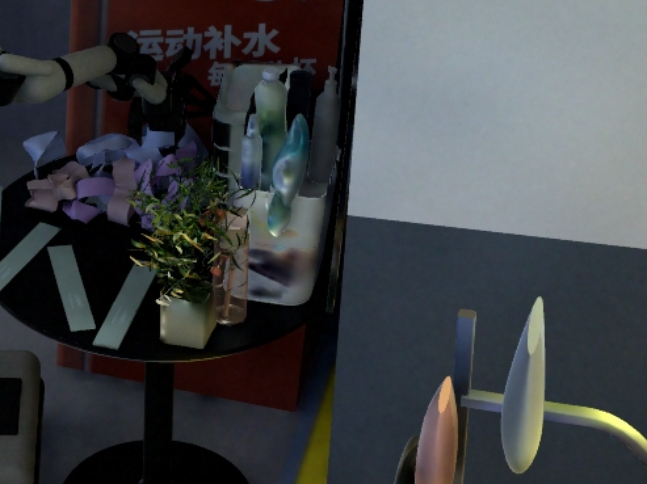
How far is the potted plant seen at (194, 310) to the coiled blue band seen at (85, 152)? approximately 0.60m
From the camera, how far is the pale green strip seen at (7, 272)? approximately 4.70m
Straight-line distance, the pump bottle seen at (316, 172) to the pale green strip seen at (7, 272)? approximately 0.66m
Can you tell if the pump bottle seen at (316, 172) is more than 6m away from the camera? no
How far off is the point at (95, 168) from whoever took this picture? approximately 5.04m
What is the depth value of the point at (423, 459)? approximately 3.13m
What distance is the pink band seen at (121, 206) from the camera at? approximately 4.84m
